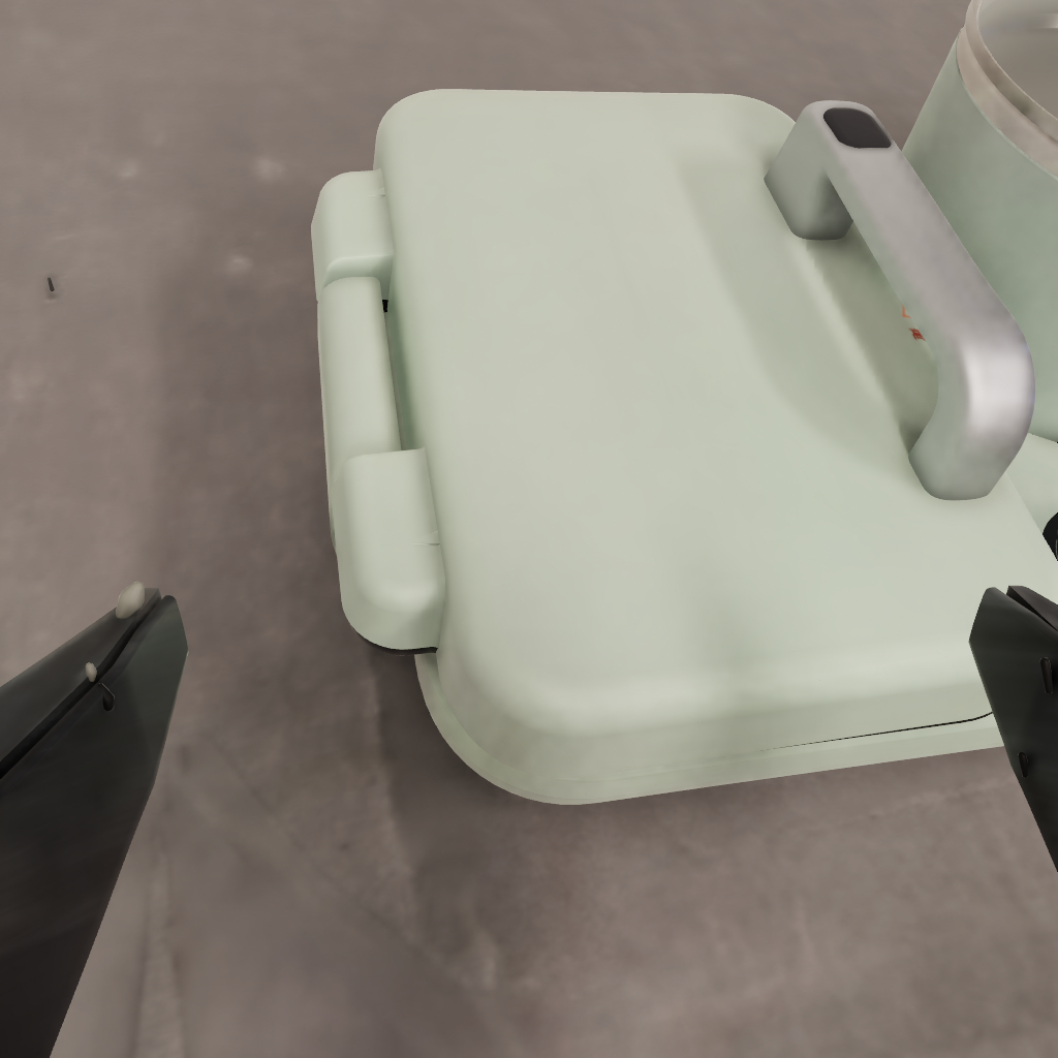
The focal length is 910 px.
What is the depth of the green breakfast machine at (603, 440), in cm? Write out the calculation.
Real span ≈ 18.7 cm
Edge pixels: (325, 458), (1033, 413)
Apparent span = √((1033 - 325)² + (458 - 413)²) = 709 px
Depth = focal length · real span / apparent span = 910 · 18.7 / 709 = 24.0 cm
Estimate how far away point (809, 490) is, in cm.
24.5
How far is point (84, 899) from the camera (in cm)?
8.7
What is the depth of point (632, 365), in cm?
26.5
